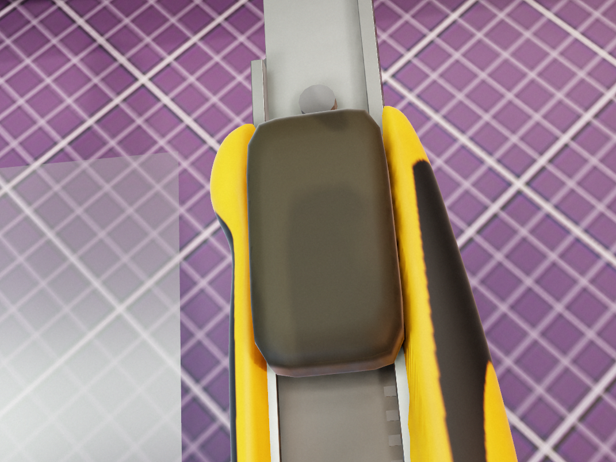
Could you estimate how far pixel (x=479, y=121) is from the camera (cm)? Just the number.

22.9

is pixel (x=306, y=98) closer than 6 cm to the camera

No

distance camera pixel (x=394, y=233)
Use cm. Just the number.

11.1

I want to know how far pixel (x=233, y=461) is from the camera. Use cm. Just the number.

10.7

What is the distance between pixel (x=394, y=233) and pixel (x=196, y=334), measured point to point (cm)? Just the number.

10.8

